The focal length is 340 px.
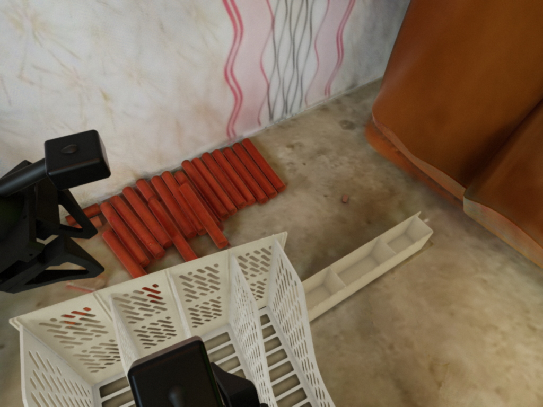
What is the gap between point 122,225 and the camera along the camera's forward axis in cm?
76.1

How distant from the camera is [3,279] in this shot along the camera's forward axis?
282mm

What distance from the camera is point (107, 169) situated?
27.7 centimetres

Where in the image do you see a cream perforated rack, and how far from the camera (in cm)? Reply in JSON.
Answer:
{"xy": [101, 308], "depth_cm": 42.6}

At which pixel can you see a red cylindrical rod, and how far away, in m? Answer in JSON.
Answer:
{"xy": [244, 174], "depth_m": 0.893}

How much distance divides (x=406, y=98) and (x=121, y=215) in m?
0.748

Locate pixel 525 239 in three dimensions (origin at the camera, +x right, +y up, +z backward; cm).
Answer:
(52.7, -7.5, -70.9)

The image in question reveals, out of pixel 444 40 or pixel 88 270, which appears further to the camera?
pixel 444 40

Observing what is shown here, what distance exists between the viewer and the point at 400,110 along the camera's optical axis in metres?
0.885

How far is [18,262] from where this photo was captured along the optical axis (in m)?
0.291

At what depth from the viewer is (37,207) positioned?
288mm

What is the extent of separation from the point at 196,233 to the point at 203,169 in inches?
7.65

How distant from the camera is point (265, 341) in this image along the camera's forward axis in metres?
0.638

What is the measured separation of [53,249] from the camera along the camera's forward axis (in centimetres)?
29.0

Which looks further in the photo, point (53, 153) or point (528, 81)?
point (528, 81)

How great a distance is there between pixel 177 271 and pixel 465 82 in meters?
0.687

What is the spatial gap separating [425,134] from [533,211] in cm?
28.7

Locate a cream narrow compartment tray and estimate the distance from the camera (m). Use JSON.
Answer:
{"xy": [378, 254], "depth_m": 0.757}

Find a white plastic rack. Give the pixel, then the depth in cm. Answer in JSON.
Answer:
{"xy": [241, 351], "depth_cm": 62.1}

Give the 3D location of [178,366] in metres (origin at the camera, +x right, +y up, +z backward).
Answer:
(-0.050, -0.088, -0.185)
